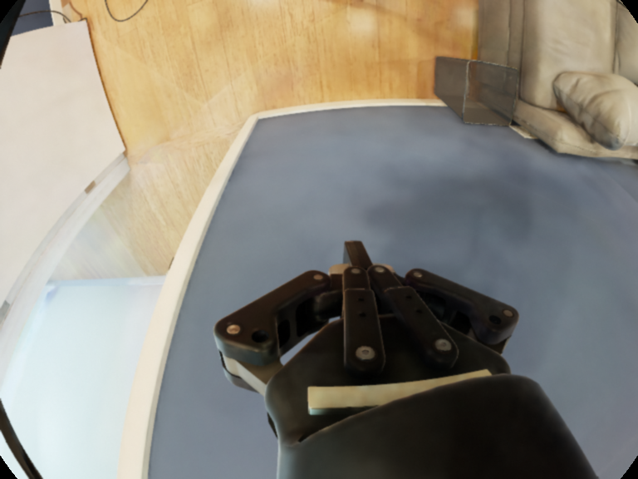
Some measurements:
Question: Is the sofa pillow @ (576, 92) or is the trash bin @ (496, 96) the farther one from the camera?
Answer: That's the trash bin.

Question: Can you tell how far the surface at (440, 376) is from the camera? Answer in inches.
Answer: Roughly 2.7 in from the viewpoint.

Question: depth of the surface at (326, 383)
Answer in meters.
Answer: About 0.067 m from the camera.

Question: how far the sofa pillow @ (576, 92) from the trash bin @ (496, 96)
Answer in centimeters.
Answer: The distance is about 39.2 cm.

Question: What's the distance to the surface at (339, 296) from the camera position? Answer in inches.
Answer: Around 4.7 in.

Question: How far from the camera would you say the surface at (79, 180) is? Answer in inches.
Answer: Estimated at 32.8 in.

